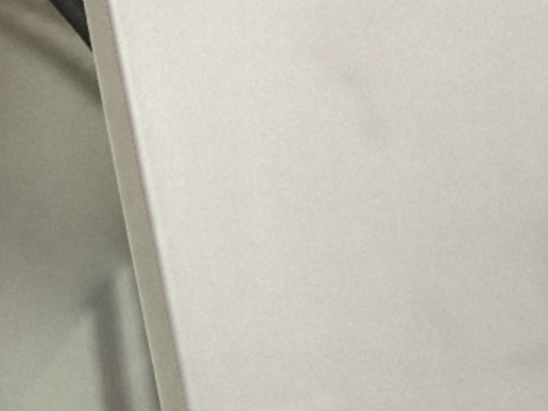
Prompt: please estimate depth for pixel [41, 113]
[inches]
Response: About 9.4in.

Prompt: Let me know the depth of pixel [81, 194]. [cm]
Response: I'd estimate 22.9cm.

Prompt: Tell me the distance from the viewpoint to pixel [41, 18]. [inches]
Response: That's 9.9in.

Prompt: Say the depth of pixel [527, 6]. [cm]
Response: That's 11.0cm.

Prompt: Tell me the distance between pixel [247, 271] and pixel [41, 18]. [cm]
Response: Estimated: 17.5cm.

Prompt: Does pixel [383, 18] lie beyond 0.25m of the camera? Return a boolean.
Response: False

